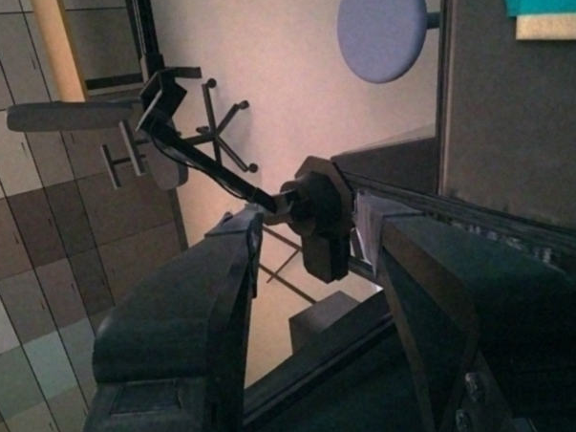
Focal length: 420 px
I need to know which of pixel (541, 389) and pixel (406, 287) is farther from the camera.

pixel (406, 287)

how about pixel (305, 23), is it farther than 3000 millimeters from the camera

no

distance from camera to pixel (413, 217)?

approximately 118 millimeters

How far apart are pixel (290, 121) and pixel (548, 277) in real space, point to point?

approximately 2060 millimeters

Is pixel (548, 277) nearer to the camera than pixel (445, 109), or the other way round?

pixel (548, 277)

